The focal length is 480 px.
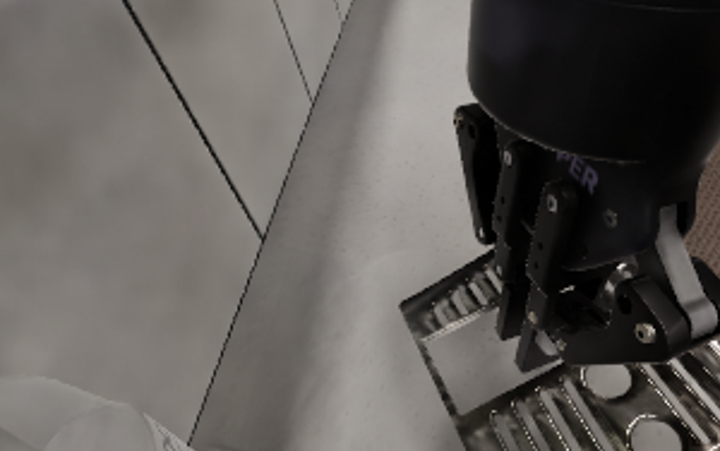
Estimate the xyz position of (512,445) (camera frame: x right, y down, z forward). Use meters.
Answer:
(0.081, 0.113, 0.223)

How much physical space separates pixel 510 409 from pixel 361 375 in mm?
114

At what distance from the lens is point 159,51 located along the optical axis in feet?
1.003

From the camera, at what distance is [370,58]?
1.975 feet

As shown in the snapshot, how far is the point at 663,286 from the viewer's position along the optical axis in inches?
4.49

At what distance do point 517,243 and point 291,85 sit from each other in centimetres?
35.9

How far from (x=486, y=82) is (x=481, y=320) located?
0.643ft

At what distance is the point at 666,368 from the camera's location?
0.170 m

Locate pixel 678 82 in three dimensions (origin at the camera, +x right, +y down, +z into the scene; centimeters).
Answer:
(6.6, -2.9, 9.1)

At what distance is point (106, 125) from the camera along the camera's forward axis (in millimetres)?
259

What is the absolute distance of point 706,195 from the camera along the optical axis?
30.5 cm

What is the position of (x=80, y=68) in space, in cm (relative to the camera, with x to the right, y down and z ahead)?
(-11.6, -6.6, 25.0)

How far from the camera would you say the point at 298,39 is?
1.713ft

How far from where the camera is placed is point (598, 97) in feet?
0.319

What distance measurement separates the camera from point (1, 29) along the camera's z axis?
217 millimetres
